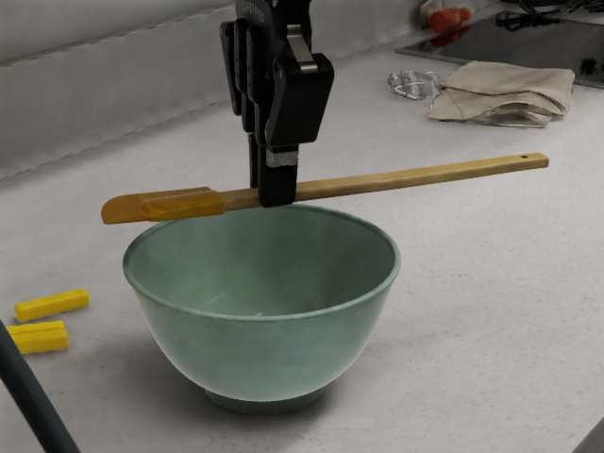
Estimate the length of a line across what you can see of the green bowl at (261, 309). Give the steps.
Actual size ≈ 13.9 cm
Edge pixels: (149, 328), (389, 290)
Size in pixels = sqrt((389 - 149)^2 + (328 - 290)^2) = 243 px
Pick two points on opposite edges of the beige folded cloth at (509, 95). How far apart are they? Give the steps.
Actual size ≈ 14.7 cm
Edge pixels: (439, 89), (569, 101)
Size in pixels = sqrt((569 - 439)^2 + (101 - 89)^2) = 131 px
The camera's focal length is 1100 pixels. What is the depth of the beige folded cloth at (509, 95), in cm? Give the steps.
Distance from the camera = focal length * actual size / size in pixels = 1100 * 14.7 / 131 = 123.4 cm
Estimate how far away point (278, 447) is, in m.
0.631
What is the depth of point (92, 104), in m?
1.110
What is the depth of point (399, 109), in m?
1.228
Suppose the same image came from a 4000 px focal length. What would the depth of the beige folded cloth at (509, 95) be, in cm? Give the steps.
Distance from the camera = focal length * actual size / size in pixels = 4000 * 14.7 / 131 = 448.9 cm
